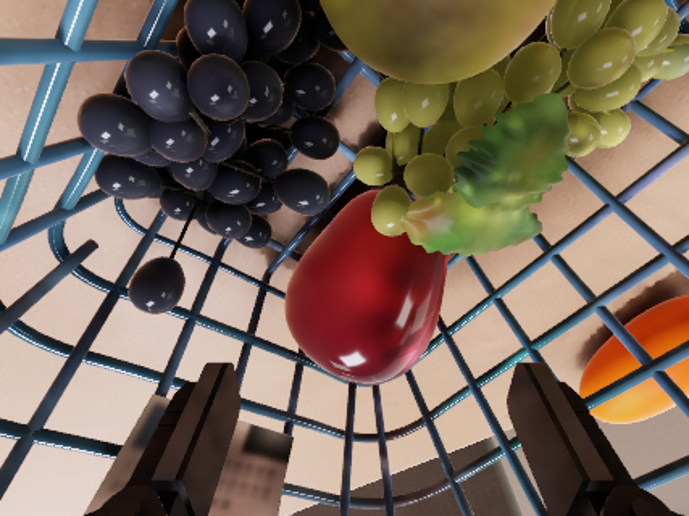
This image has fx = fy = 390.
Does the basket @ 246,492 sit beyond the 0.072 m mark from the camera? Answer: yep
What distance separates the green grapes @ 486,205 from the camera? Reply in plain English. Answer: Looks like 0.126 m.
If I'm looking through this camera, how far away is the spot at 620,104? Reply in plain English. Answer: Its depth is about 0.130 m.
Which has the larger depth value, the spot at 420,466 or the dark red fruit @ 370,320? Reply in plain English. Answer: The spot at 420,466 is further away.
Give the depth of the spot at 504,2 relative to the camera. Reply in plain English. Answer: The camera is 0.080 m from the spot at 504,2.
